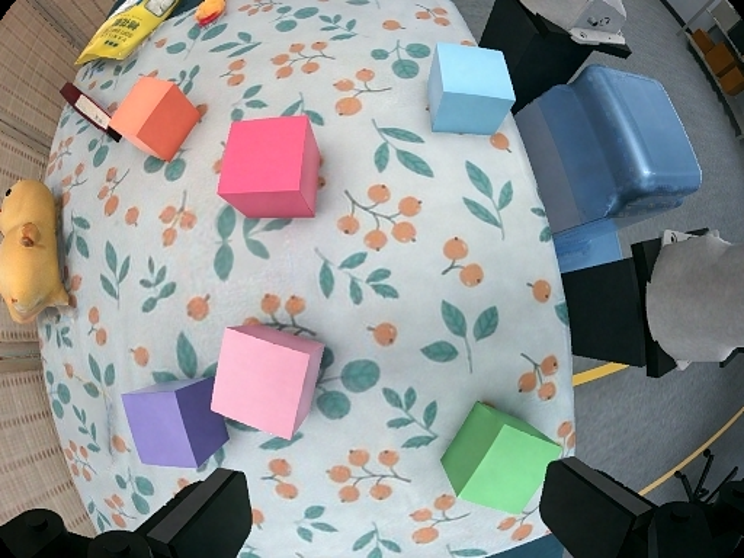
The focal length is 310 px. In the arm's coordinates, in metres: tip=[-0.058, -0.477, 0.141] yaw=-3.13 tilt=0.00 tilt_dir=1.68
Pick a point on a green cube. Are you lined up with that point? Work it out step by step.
Green cube: at (494, 455)
Spot straight below the gripper: (380, 369)
Offset right in the picture: about 0.087 m
Offset up in the picture: about -0.061 m
Picture right, in the arm's axes = (cos(yaw), sin(yaw)) = (cos(-3.13), sin(-3.13)) = (-1.000, -0.012)
Picture up, in the arm's axes = (-sin(yaw), cos(yaw)) = (0.012, -1.000)
Move = offset right * picture right + offset up * picture up = 0.087 * (-1.000, -0.012) + (-0.061) * (0.012, -1.000) = (-0.088, 0.060) m
Target = tip + move = (-0.058, -0.477) + (-0.088, 0.060) = (-0.146, -0.417) m
Length of the move = sqrt((-0.088)^2 + 0.060^2) = 0.107 m
Lined up (within 0.02 m)? 0.107 >= 0.02, so no
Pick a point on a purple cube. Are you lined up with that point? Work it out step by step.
Purple cube: at (167, 414)
Spot straight below the gripper: (380, 369)
Offset right in the picture: about -0.178 m
Offset up in the picture: about -0.038 m
Picture right, in the arm's axes = (cos(yaw), sin(yaw)) = (cos(-3.13), sin(-3.13)) = (-1.000, -0.012)
Picture up, in the arm's axes = (-sin(yaw), cos(yaw)) = (0.012, -1.000)
Move = offset right * picture right + offset up * picture up = -0.178 * (-1.000, -0.012) + (-0.038) * (0.012, -1.000) = (0.178, 0.040) m
Target = tip + move = (-0.058, -0.477) + (0.178, 0.040) = (0.120, -0.437) m
Length of the move = sqrt(0.178^2 + 0.040^2) = 0.182 m
Lined up (within 0.02 m)? 0.182 >= 0.02, so no
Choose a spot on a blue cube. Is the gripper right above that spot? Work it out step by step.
Blue cube: at (480, 105)
Spot straight below the gripper: (380, 369)
Offset right in the picture: about 0.092 m
Offset up in the picture: about 0.242 m
Picture right, in the arm's axes = (cos(yaw), sin(yaw)) = (cos(-3.13), sin(-3.13)) = (-1.000, -0.012)
Picture up, in the arm's axes = (-sin(yaw), cos(yaw)) = (0.012, -1.000)
Move = offset right * picture right + offset up * picture up = 0.092 * (-1.000, -0.012) + 0.242 * (0.012, -1.000) = (-0.089, -0.243) m
Target = tip + move = (-0.058, -0.477) + (-0.089, -0.243) = (-0.147, -0.720) m
Length of the move = sqrt((-0.089)^2 + (-0.243)^2) = 0.259 m
Lined up (within 0.02 m)? 0.259 >= 0.02, so no
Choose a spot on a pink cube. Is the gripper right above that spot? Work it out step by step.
Pink cube: at (266, 359)
Spot straight below the gripper: (380, 369)
Offset right in the picture: about -0.084 m
Offset up in the picture: about 0.018 m
Picture right, in the arm's axes = (cos(yaw), sin(yaw)) = (cos(-3.13), sin(-3.13)) = (-1.000, -0.012)
Picture up, in the arm's axes = (-sin(yaw), cos(yaw)) = (0.012, -1.000)
Move = offset right * picture right + offset up * picture up = -0.084 * (-1.000, -0.012) + 0.018 * (0.012, -1.000) = (0.084, -0.017) m
Target = tip + move = (-0.058, -0.477) + (0.084, -0.017) = (0.026, -0.494) m
Length of the move = sqrt(0.084^2 + (-0.017)^2) = 0.086 m
Lined up (within 0.02 m)? 0.086 >= 0.02, so no
